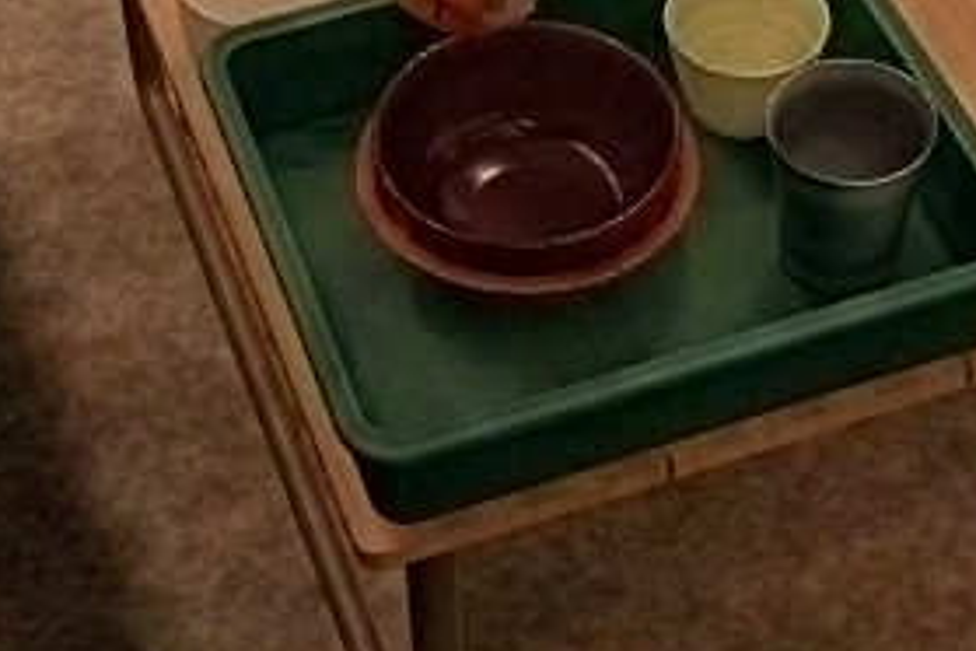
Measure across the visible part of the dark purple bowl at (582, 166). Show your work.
Actual size ~ 14.6 cm
Opposite edges: (370, 148), (682, 148)
Size in pixels = 682 - 370 = 312 px
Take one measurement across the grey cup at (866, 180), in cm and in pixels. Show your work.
Actual size ~ 6.7 cm
Opposite edges: (773, 180), (920, 180)
Size in pixels = 920 - 773 = 147 px
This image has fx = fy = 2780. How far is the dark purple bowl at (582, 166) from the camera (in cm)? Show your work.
Depth = focal length * actual size / size in pixels = 2780 * 14.6 / 312 = 130.1 cm
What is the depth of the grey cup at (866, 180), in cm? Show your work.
Depth = focal length * actual size / size in pixels = 2780 * 6.7 / 147 = 126.7 cm
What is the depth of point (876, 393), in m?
1.290
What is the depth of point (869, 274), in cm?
131.2
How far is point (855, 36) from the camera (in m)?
1.393
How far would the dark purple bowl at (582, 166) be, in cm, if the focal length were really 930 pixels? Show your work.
Depth = focal length * actual size / size in pixels = 930 * 14.6 / 312 = 43.5 cm
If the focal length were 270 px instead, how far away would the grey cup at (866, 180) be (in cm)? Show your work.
Depth = focal length * actual size / size in pixels = 270 * 6.7 / 147 = 12.3 cm
